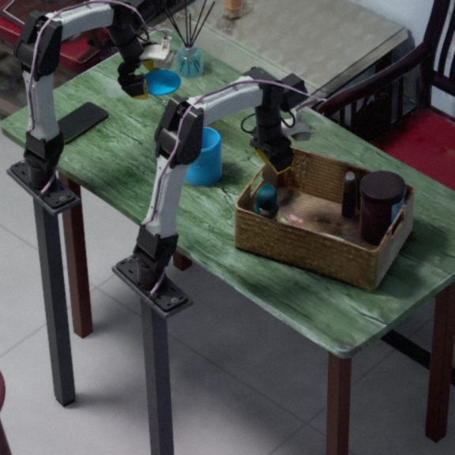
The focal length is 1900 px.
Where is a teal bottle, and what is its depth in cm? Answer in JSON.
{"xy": [193, 65], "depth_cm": 494.7}
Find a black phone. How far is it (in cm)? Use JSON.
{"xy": [77, 123], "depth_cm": 483.0}
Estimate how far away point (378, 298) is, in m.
4.314
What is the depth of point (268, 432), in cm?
503.6
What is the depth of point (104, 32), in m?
5.538
